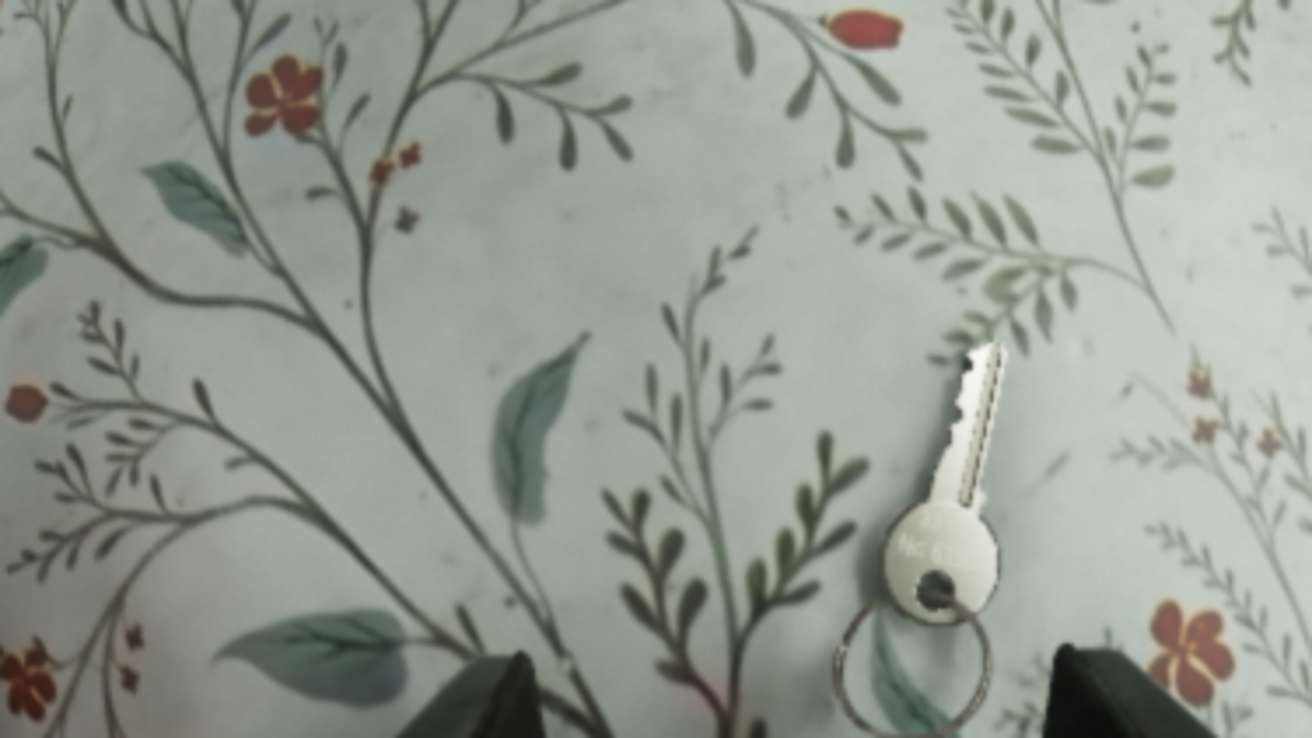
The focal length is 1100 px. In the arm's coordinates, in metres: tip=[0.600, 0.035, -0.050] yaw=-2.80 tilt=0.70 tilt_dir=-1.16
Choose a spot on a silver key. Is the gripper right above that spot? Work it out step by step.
Silver key: pixel (953, 550)
Going straight down, the gripper lands at: (810, 690)
Offset right in the image ≈ 0.018 m
Offset up in the image ≈ 0.019 m
Image right, in the arm's axes = (cos(yaw), sin(yaw)) = (cos(-2.80), sin(-2.80)) = (-0.942, -0.335)
Image up, in the arm's axes = (-sin(yaw), cos(yaw)) = (0.335, -0.942)
Move = offset right · image right + offset up · image up = 0.018 · (-0.942, -0.335) + 0.019 · (0.335, -0.942) = (-0.011, -0.024) m
Goal = tip + move = (0.600, 0.035) + (-0.011, -0.024) = (0.589, 0.011) m
Length of the move = √((-0.011)² + (-0.024)²) = 0.026 m
Lined up (within 0.02 m)? 0.026 ≥ 0.02, so no
